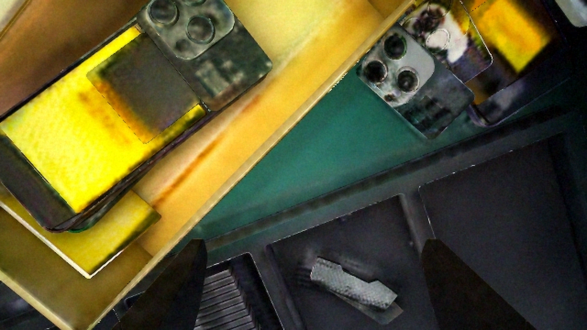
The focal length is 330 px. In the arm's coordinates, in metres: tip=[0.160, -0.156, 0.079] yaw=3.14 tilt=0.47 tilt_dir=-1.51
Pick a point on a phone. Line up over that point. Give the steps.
Phone: pixel (44, 145)
Spot straight below the gripper: (309, 177)
Offset right in the picture ≈ -0.144 m
Offset up in the picture ≈ 0.030 m
Picture right, in the arm's axes = (cos(yaw), sin(yaw)) = (cos(3.14), sin(3.14)) = (-1.000, 0.002)
Picture up, in the arm's axes = (-sin(yaw), cos(yaw)) = (-0.002, -1.000)
Move = offset right · picture right + offset up · picture up = -0.144 · (-1.000, 0.002) + 0.030 · (-0.002, -1.000) = (0.144, -0.030) m
Goal = tip + move = (0.160, -0.156) + (0.144, -0.030) = (0.304, -0.186) m
Distance to move = √(0.144² + (-0.030)²) = 0.147 m
Lined up before the move (within 0.02 m)? 0.147 ≥ 0.02, so no
